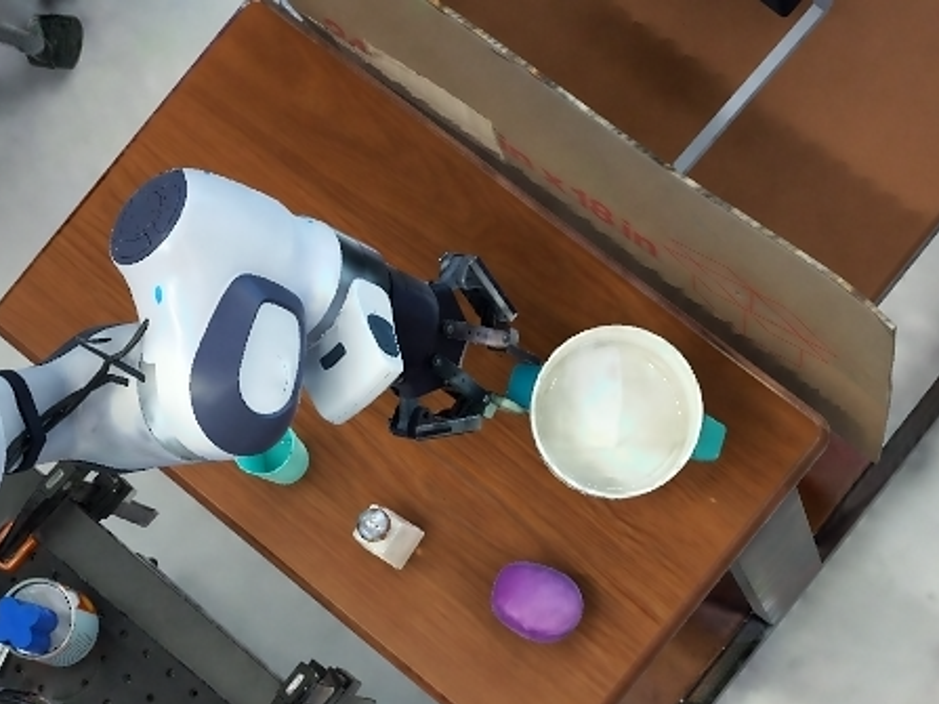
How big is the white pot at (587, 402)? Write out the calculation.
Actual size ≈ 13.3 cm
Opposite edges: (575, 334), (655, 487)
Apparent size = sqrt((655 - 575)^2 + (487 - 334)^2) = 173 px
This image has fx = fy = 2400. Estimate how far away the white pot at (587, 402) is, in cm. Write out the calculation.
Distance from the camera = focal length * actual size / apparent size = 2400 * 13.3 / 173 = 184.5 cm
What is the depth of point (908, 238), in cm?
193.7
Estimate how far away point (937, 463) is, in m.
2.530
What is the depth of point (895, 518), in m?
2.528
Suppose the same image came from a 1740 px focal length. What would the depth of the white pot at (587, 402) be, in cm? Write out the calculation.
Distance from the camera = focal length * actual size / apparent size = 1740 * 13.3 / 173 = 133.8 cm
